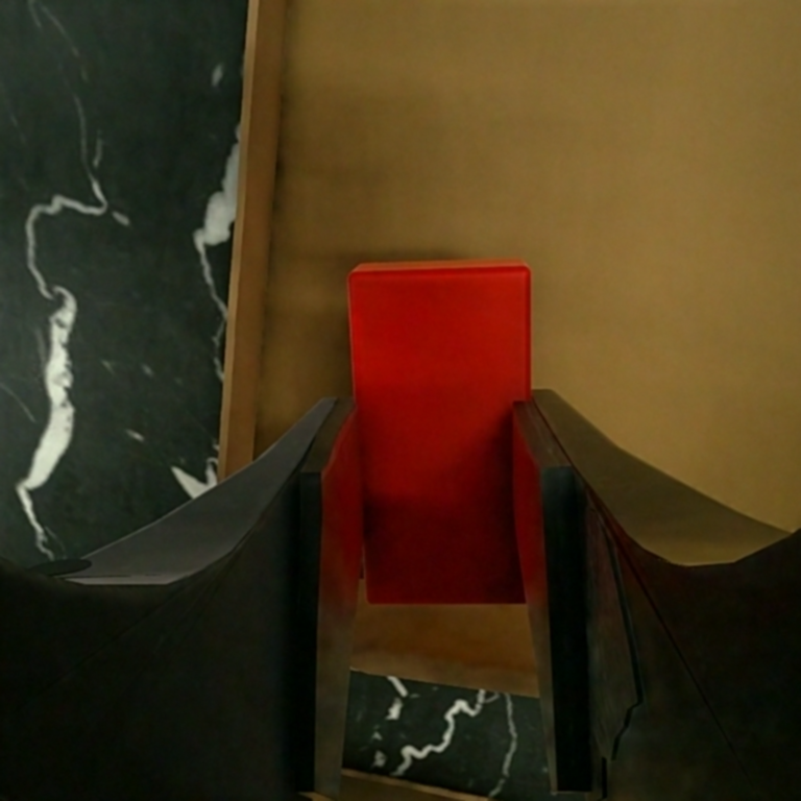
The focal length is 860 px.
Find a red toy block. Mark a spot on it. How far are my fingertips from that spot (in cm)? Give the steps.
Where the fingertips would meet: at (442, 376), depth ≈ 14.4 cm
Red toy block: at (453, 332), depth ≈ 13.7 cm
Forward = object depth - fingertip depth = 13.7 - 14.4 = -0.7 cm
Right of the fingertips ≈ 0.1 cm
Down from the fingertips ≈ -0.7 cm
Straight-line distance = √(forward² + right² + down²) = √((-0.7)² + 0.1² + (-0.7)²) = 1.0 cm
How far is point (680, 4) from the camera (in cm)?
16.7
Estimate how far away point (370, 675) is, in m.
0.211
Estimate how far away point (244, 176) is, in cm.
15.1
